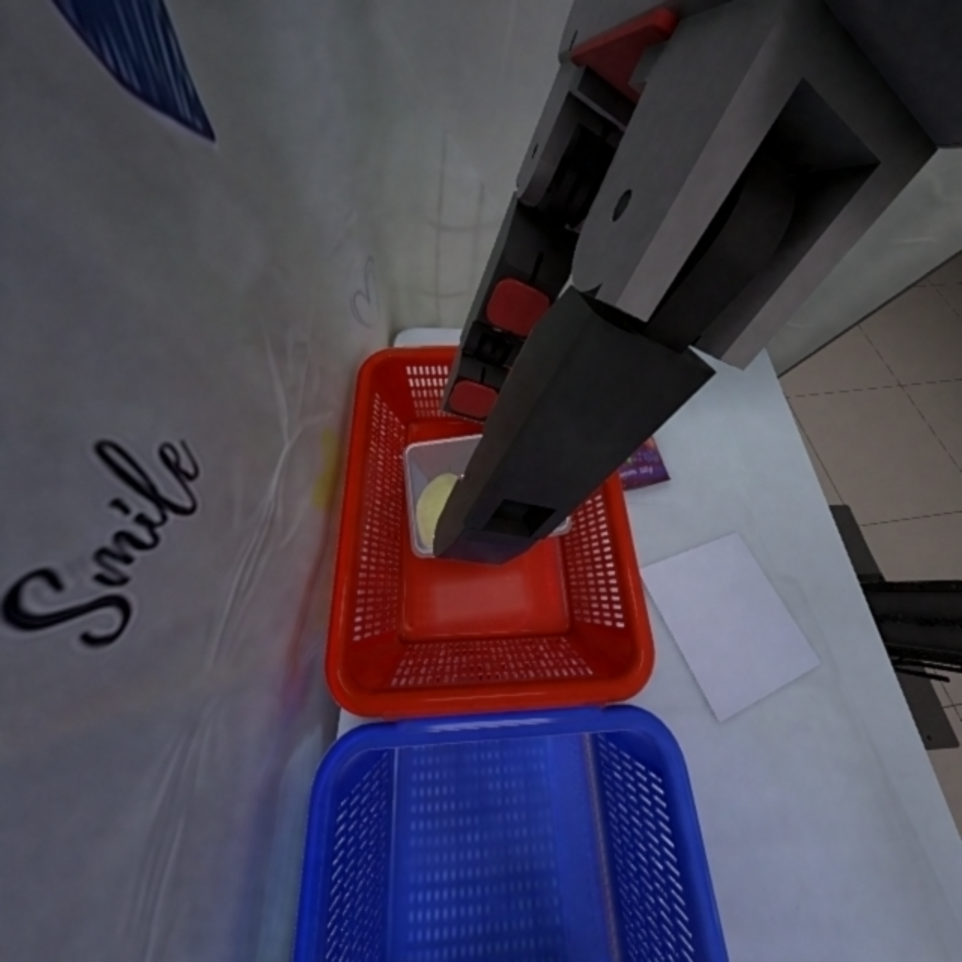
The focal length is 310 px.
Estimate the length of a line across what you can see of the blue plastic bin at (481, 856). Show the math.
True size ≈ 27.0 cm
Opposite edges: (305, 832), (701, 832)
Apparent size = 701 - 305 = 396 px
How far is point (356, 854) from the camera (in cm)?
23.5
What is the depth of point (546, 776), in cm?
30.4
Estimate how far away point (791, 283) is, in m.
0.06
